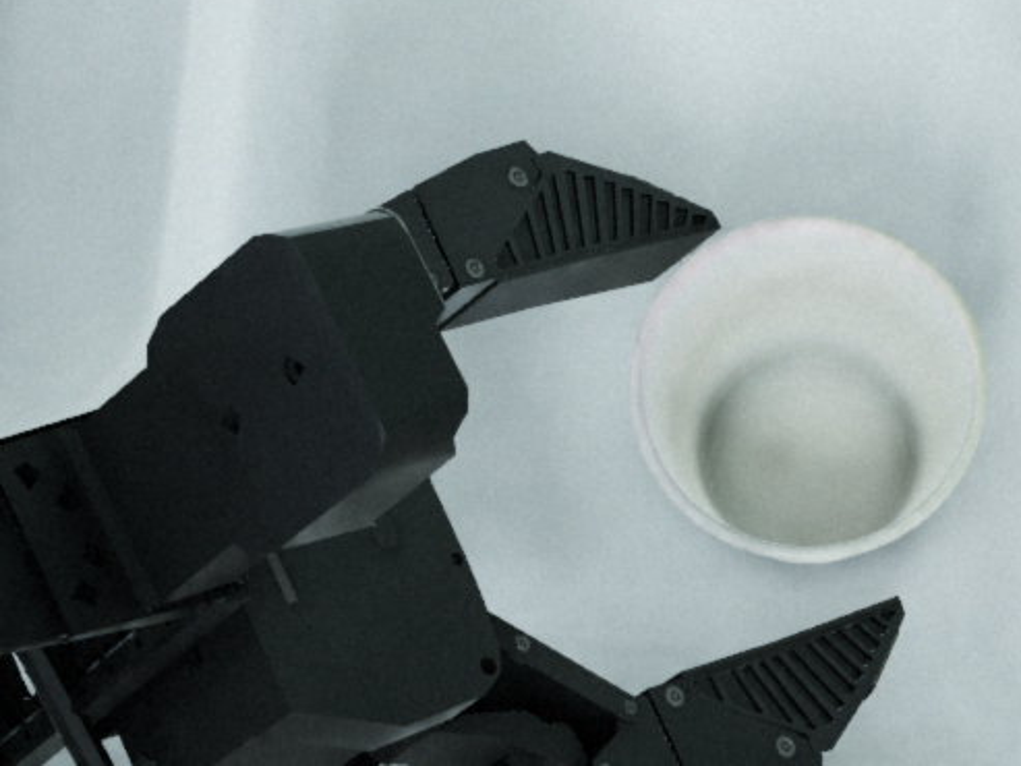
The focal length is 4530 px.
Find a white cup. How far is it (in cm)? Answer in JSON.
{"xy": [881, 379], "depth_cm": 102.9}
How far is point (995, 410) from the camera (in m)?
1.027
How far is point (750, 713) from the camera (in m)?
0.931
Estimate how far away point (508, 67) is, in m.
1.053
